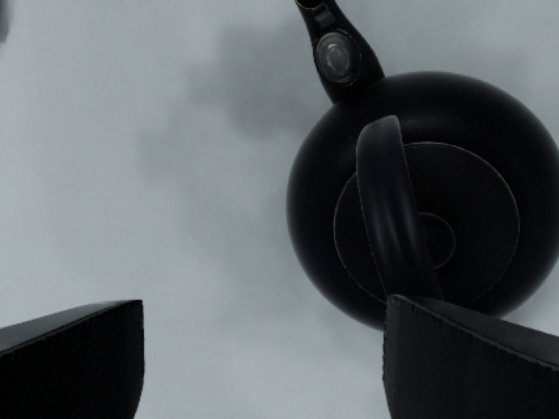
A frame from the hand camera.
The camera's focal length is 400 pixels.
Figure out whether the black teapot at (359, 80) or the spot at (190, 405) is nearer the camera. -> The black teapot at (359, 80).
What depth does the camera see the spot at (227, 337) at? -> Roughly 30.9 centimeters.
What's the camera depth reading for the spot at (445, 236)? -> Roughly 14.4 centimeters.
I'd like the distance from the camera to the spot at (405, 335). -> Roughly 6.9 centimeters.
Say the depth of the spot at (449, 169). -> Roughly 15.5 centimeters.
